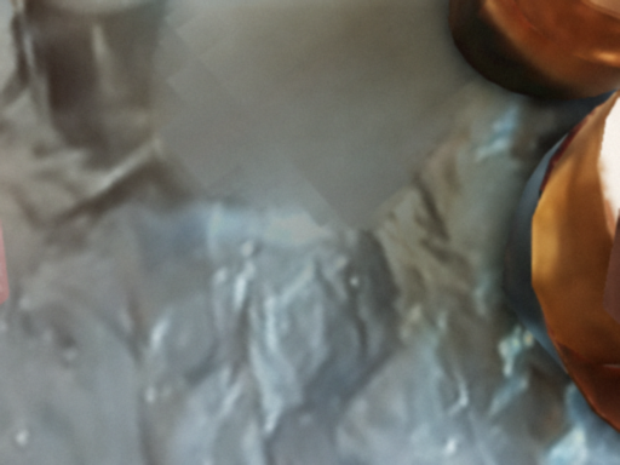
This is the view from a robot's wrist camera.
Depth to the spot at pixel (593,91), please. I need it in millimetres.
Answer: Measured from the camera, the spot at pixel (593,91) is 174 mm away.
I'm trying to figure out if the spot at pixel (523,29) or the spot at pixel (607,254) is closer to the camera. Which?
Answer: Depth-wise, of the spot at pixel (523,29) and the spot at pixel (607,254), the nearer is the spot at pixel (607,254).
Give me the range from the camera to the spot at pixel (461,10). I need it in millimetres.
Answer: Measured from the camera, the spot at pixel (461,10) is 177 mm away.
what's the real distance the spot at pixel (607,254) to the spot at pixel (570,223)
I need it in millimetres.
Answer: Measured in 3D, the distance from the spot at pixel (607,254) to the spot at pixel (570,223) is 11 mm.
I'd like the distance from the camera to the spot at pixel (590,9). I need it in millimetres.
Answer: The distance from the camera to the spot at pixel (590,9) is 143 mm.
